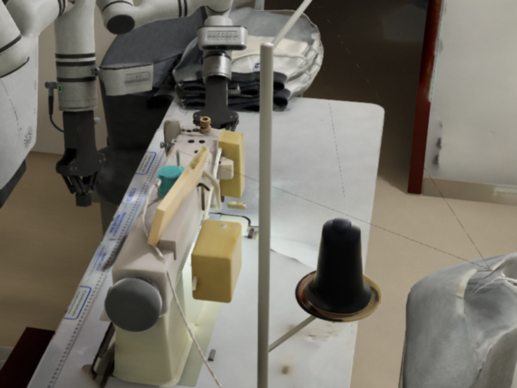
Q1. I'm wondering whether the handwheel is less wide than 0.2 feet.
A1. no

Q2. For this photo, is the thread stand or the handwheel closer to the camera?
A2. thread stand

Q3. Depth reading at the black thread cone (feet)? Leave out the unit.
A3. 4.9

